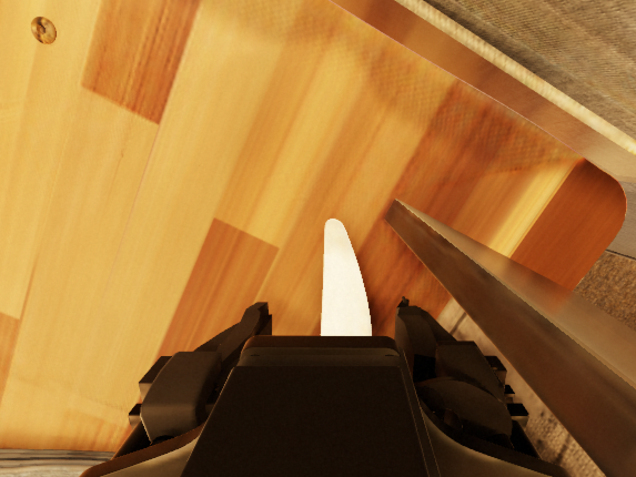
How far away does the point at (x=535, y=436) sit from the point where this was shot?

About 0.073 meters

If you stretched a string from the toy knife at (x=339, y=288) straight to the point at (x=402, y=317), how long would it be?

About 0.035 meters

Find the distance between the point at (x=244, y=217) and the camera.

About 0.132 meters

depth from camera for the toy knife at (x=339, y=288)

About 0.133 meters

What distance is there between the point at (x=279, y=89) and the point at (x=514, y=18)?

About 0.099 meters

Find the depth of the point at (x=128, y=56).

About 0.118 meters

